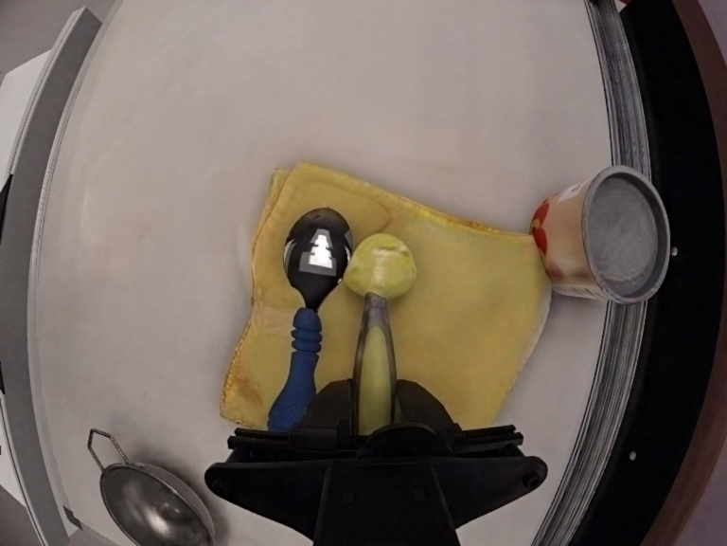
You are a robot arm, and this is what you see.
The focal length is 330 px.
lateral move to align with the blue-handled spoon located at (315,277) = 2.7 centimetres left
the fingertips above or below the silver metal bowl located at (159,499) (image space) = above
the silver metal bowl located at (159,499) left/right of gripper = left
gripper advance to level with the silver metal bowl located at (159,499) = 3.2 centimetres
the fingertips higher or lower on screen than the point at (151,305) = lower
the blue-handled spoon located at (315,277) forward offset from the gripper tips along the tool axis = 1.2 centimetres
